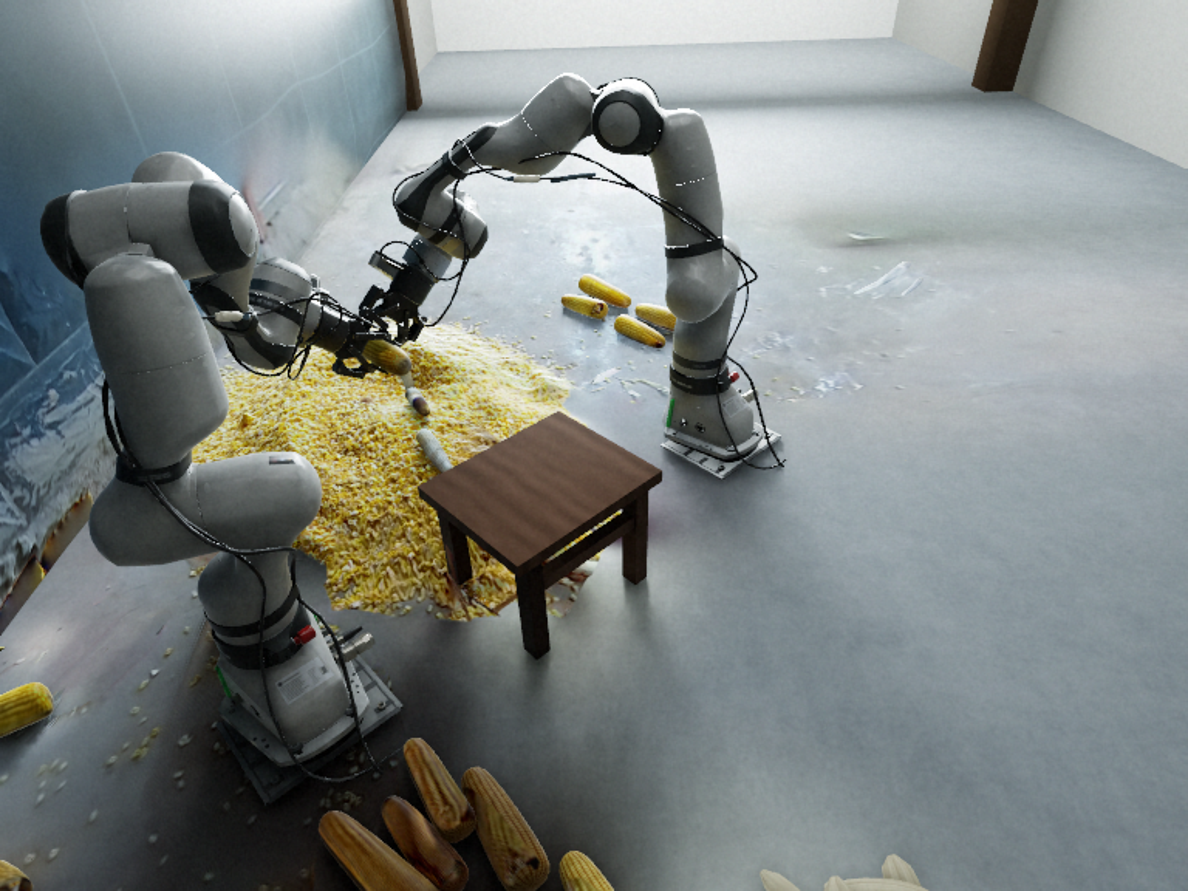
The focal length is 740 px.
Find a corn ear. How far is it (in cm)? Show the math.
Location: (523, 867)
Endpoints: (481, 839), (524, 818)
Apparent span = √((524 − 481)² + (839 − 818)²) = 48 px
Real span ≈ 5.6 cm
Distance from the camera = focal length × real span ÷ apparent span = 740 × 5.6 ÷ 48 = 86.3 cm
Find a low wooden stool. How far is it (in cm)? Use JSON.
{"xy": [512, 508], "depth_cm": 110.0}
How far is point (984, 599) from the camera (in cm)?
123.6
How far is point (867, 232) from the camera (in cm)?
256.7
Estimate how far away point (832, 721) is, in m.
1.060
